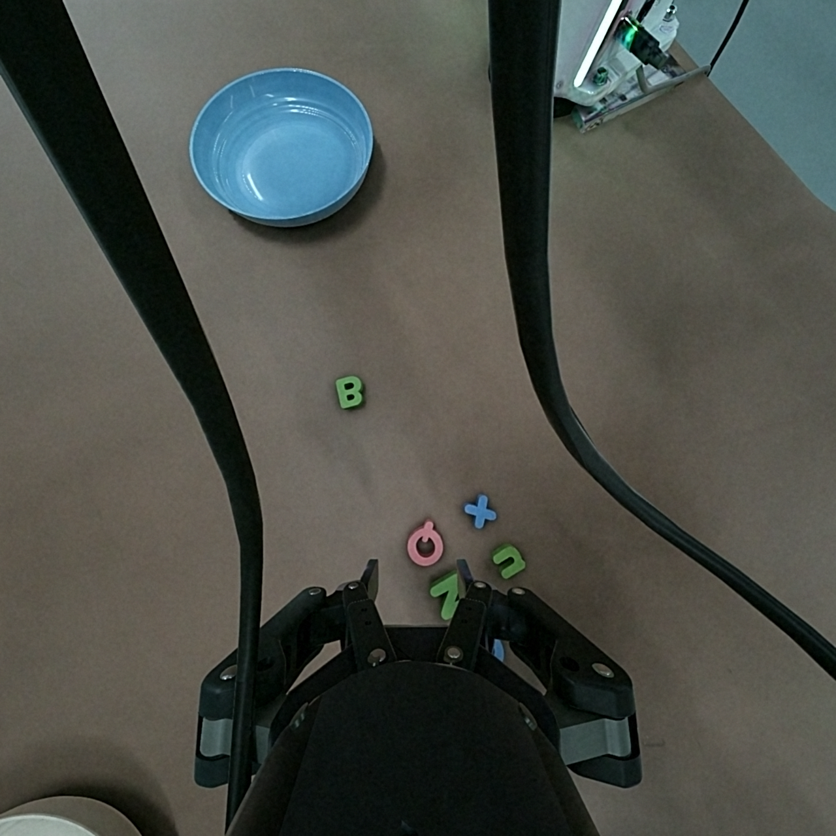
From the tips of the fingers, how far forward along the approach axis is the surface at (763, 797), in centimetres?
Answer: 6.0 cm
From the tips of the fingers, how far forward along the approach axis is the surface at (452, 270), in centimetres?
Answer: 5.6 cm
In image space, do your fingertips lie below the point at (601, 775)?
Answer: no
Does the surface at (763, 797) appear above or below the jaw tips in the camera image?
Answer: below
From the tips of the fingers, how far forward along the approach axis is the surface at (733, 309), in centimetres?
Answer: 5.8 cm
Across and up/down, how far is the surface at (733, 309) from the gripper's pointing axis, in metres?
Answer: right: 0.353 m, up: 0.243 m
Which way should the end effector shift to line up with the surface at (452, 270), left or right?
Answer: right
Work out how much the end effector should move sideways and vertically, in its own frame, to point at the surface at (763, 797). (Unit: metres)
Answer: right: 0.295 m, down: 0.204 m
